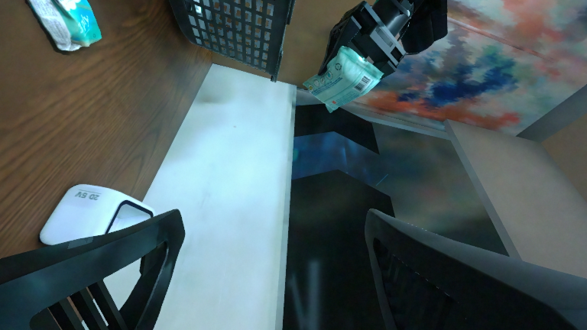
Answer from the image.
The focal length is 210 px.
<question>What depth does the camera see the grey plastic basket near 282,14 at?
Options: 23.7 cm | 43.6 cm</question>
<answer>43.6 cm</answer>
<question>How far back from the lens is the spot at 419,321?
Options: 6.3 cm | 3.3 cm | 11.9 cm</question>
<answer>6.3 cm</answer>
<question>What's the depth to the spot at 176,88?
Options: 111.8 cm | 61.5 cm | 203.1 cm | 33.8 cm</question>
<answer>61.5 cm</answer>
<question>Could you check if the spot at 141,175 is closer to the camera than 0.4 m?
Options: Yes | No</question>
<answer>No</answer>
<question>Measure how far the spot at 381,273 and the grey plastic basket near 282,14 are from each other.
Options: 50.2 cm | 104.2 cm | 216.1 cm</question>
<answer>50.2 cm</answer>
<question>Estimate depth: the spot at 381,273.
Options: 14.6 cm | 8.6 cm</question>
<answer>8.6 cm</answer>
